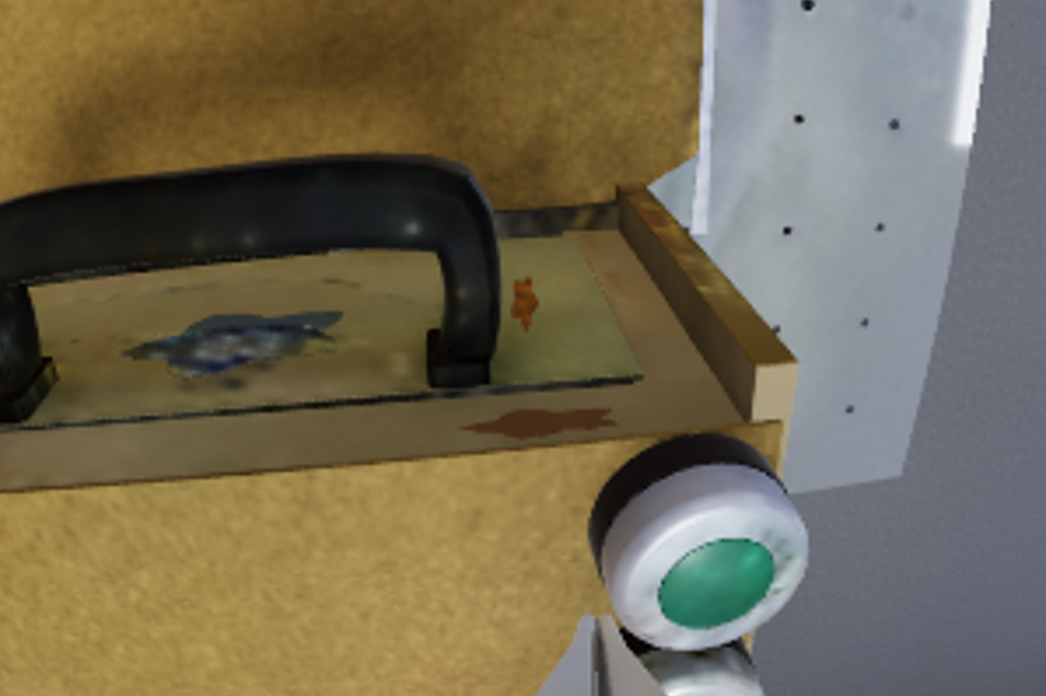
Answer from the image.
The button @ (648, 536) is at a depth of 25 cm.
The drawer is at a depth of 38 cm.
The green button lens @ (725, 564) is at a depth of 26 cm.
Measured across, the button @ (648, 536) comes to 7 cm.
